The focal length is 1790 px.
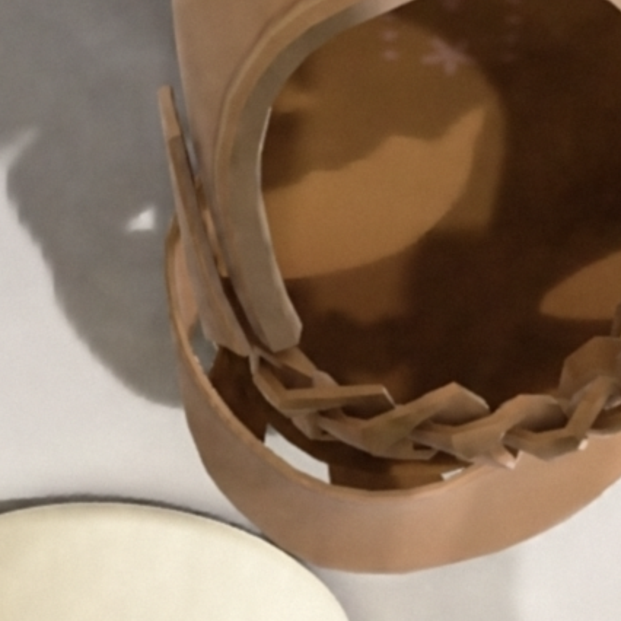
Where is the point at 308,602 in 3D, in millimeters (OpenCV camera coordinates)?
(0, 49, 303)

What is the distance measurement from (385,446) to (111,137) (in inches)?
3.28

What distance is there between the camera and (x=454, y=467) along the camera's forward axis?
0.268 metres

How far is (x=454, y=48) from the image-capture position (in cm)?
20.6

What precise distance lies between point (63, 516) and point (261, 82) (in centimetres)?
16.1

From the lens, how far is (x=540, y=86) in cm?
21.1

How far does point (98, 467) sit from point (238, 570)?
2.8 cm

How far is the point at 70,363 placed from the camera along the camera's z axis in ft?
0.903

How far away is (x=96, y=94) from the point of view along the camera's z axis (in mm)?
235

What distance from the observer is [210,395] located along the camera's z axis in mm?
211

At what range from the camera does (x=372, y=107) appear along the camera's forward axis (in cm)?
21.4

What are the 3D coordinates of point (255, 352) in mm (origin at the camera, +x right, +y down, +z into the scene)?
(-5, 4, 180)

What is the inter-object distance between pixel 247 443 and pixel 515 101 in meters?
0.052

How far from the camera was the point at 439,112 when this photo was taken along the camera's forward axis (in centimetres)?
21.5

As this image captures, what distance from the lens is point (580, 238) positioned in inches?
9.16

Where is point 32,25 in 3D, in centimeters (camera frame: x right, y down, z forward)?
(-3.5, -3.6, 22.7)
